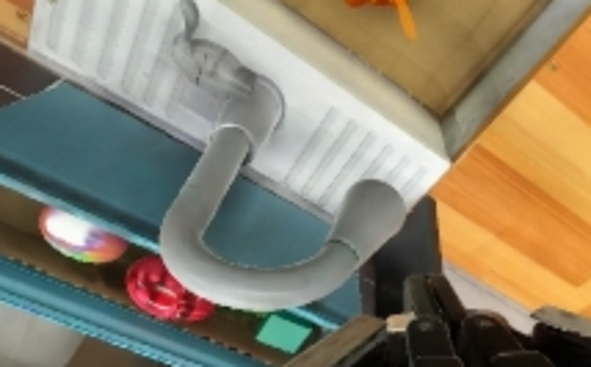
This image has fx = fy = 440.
<question>Between the point at (374, 260) and the point at (274, 111), what's closest to the camera?</question>
<answer>point at (274, 111)</answer>
<question>camera to the gray faucet lever at (189, 53) distance pls
I need it in inches. Just the number.</question>
<answer>12.8</answer>
<question>Which is nearer in depth, the point at (390, 81) or the point at (241, 241)?</question>
<answer>point at (241, 241)</answer>
<question>Tell me how far it is between the gray faucet lever at (189, 53) and the point at (390, 81). I need it in inches. Just the number.</question>
<answer>8.7</answer>
